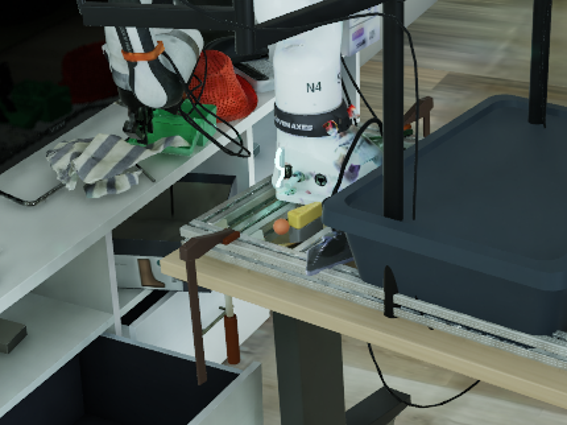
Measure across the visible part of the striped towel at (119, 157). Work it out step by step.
Actual size ≈ 10.9 cm
Edge pixels: (115, 134), (125, 189)
Size in the image = √((125 − 115)² + (189 − 134)²) = 56 px
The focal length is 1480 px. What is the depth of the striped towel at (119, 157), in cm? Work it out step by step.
Depth = focal length × actual size ÷ size in the image = 1480 × 10.9 ÷ 56 = 288.1 cm
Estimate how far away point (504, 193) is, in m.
2.17
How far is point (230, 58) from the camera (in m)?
3.23
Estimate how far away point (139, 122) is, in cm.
290.8
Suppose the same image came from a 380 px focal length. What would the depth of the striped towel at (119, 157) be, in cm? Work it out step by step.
Depth = focal length × actual size ÷ size in the image = 380 × 10.9 ÷ 56 = 74.0 cm
